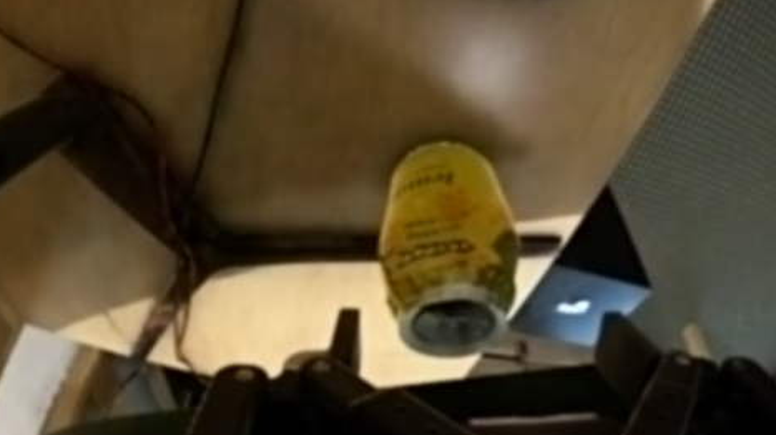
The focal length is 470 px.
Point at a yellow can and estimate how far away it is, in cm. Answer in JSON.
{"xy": [454, 200], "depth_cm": 24.6}
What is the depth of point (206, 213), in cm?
32.5
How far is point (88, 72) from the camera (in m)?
0.24
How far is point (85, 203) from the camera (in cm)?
32.5
